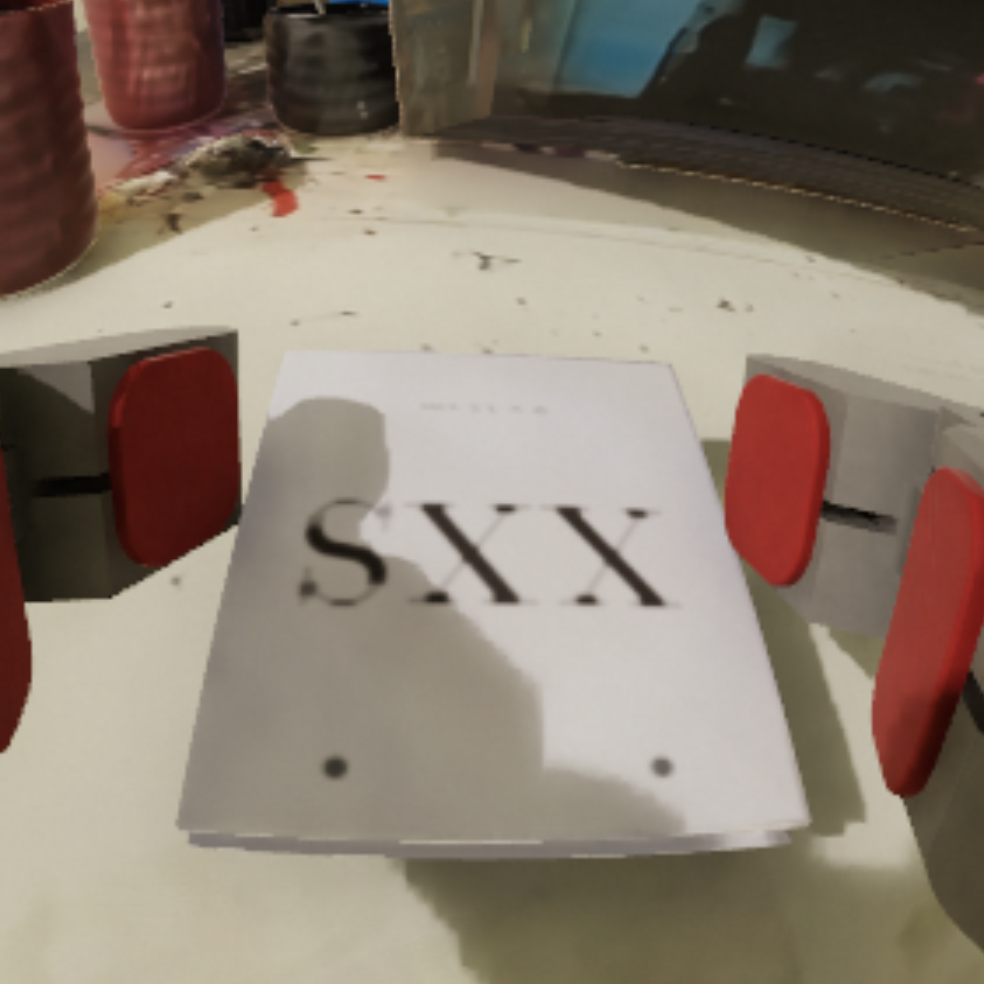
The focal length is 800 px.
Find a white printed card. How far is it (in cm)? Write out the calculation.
Pixel: (393, 537)
Endpoints: (220, 604), (752, 604)
Size in the image = 752 − 220 = 532 px
Physical size ≈ 8.9 cm
Depth = focal length × physical size / size in the image = 800 × 8.9 / 532 = 13.4 cm
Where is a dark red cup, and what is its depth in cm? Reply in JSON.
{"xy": [12, 124], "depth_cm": 20.5}
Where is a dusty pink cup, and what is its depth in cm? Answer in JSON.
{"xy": [134, 15], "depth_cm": 28.9}
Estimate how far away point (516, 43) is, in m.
0.24
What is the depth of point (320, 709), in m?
0.11
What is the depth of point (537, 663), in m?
0.12
